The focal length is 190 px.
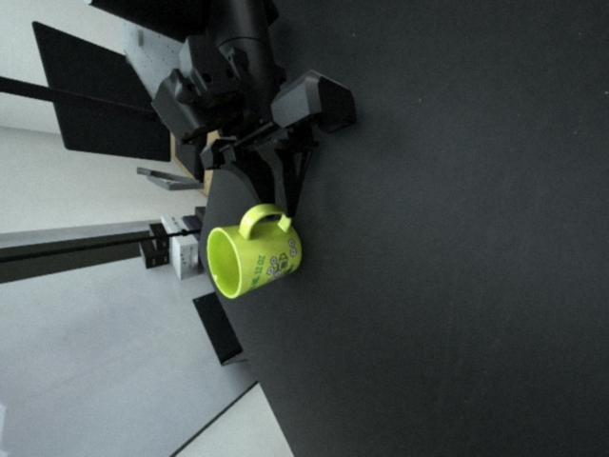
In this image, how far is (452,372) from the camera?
0.528 ft

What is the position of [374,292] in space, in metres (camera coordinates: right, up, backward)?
(0.075, -0.069, -0.199)

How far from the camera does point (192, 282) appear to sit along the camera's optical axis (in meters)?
1.39

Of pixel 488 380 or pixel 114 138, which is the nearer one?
pixel 488 380

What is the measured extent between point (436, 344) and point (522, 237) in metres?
0.11

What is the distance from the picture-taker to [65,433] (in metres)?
0.70

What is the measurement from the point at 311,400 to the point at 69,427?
1113mm

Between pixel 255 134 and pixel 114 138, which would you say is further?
pixel 114 138

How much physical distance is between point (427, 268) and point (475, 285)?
0.03 metres

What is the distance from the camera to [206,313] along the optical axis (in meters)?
1.16

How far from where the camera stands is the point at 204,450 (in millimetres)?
774

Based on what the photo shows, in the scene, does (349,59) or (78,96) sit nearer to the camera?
(349,59)

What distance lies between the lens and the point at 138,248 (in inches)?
58.09

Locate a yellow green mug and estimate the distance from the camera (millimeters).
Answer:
[236, 269], 267 millimeters

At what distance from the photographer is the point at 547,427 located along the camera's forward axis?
127 millimetres

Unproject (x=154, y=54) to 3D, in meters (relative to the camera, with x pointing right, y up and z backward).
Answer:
(-0.339, 0.392, -0.421)

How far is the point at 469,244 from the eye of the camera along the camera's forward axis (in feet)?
0.46

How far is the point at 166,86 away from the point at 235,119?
0.189ft
